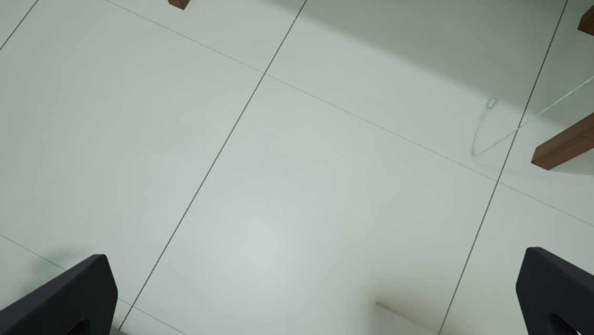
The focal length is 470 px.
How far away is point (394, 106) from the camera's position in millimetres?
1113

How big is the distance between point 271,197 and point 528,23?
2.576 ft

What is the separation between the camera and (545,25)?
3.875 ft

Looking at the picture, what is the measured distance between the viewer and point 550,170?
107.7cm

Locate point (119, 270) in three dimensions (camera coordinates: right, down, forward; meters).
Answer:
(-0.380, 0.219, 0.998)

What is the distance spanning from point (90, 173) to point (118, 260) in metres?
0.21

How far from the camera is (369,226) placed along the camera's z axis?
1.03 metres

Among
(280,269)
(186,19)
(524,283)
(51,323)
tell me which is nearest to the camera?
(51,323)

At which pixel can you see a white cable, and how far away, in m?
(492, 100), 1.114 m

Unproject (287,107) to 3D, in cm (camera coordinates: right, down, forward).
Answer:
(-2.3, -14.3, 110.7)

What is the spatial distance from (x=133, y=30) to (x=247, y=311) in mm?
726

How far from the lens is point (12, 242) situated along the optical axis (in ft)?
3.31

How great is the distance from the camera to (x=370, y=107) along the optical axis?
1111 mm

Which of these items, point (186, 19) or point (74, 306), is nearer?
point (74, 306)

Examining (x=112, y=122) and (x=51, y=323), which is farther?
(x=112, y=122)

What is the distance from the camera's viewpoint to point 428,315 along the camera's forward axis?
3.233 feet

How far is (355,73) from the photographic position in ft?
3.72

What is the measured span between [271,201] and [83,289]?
0.95m
